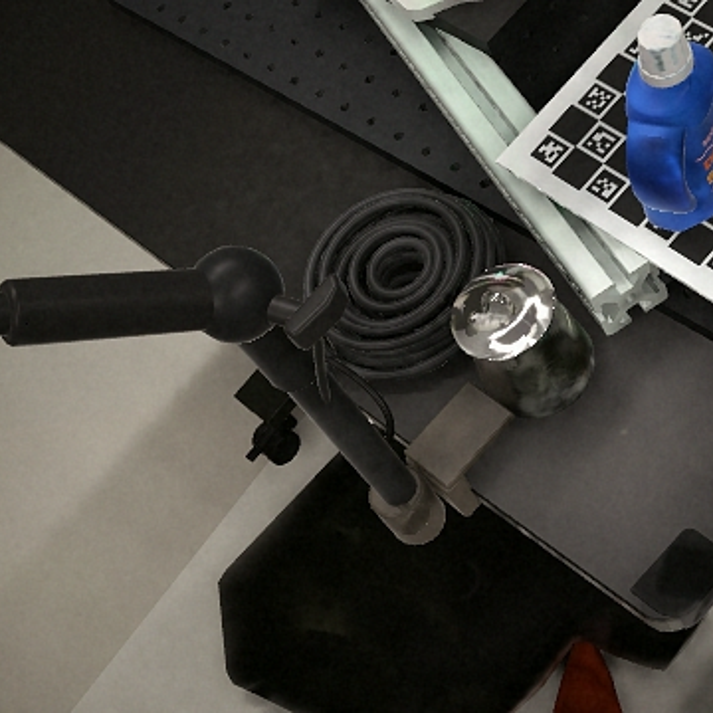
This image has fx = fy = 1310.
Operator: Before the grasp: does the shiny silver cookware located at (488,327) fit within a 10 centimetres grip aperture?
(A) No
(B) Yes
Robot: (B) Yes
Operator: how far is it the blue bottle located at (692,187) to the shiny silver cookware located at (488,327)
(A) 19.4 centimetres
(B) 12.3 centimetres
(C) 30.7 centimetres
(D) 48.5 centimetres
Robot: (B) 12.3 centimetres
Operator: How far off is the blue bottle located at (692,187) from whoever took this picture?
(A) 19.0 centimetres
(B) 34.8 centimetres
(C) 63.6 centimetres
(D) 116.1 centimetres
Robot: (C) 63.6 centimetres
